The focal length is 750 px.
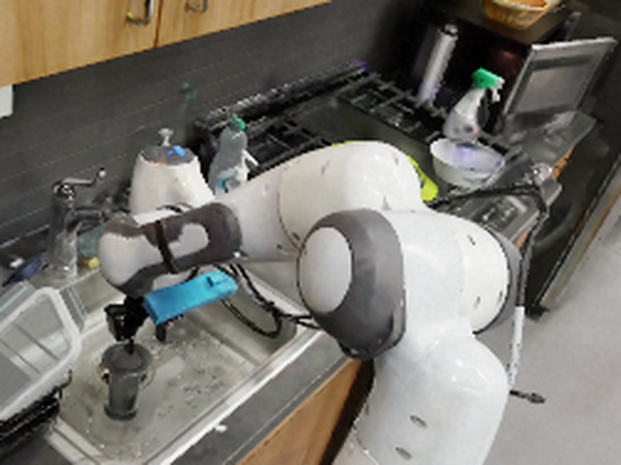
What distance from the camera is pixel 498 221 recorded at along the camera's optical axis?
5.856 feet

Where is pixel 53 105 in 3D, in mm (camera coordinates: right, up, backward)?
(-454, 223, -1321)

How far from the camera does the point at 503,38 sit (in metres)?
2.10

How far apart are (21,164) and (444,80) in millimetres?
1320

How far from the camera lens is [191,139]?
174.5 cm

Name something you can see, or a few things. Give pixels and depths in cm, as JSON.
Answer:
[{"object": "gray cylinder", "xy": [122, 377], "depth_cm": 118.6}]

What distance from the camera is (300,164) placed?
0.72 metres

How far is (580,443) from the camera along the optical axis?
2.58m

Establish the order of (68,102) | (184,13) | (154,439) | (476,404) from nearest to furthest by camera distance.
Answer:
(476,404), (184,13), (154,439), (68,102)

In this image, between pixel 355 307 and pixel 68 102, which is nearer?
pixel 355 307

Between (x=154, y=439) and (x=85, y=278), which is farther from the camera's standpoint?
(x=85, y=278)

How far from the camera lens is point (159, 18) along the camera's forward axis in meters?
0.99

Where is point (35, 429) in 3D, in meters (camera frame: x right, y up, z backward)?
(-0.382, -0.273, -1.003)

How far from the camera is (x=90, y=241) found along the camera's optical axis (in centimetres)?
140.4

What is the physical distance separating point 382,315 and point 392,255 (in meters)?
0.05

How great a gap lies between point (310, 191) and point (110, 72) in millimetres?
846

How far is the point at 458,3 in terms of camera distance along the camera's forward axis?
2248 mm

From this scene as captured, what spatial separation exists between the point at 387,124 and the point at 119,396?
3.487ft
